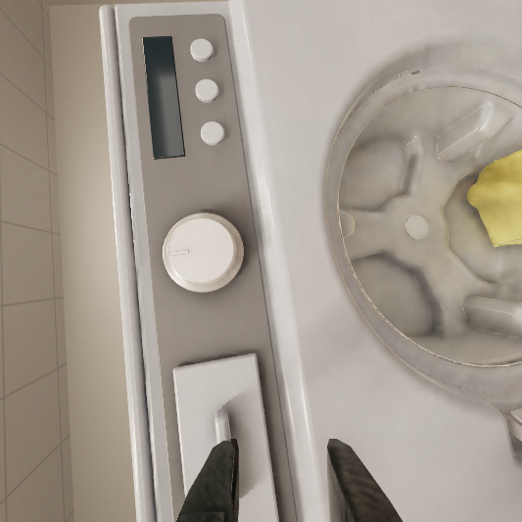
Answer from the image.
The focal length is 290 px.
<question>Tell me the distance from the viewpoint to the washing machine dial seen at (192, 264). A rough figure will do.</question>
<answer>17 cm.</answer>
<question>What planar move lines the claw up with the washing machine dial seen at (192, 264), no forward motion? A rough figure will do.</question>
<answer>Left 5 cm; up 8 cm.</answer>
<question>As seen by the hand camera, should the hand move up or down to line up on the spot at (481, 153)?</question>
<answer>Up.</answer>
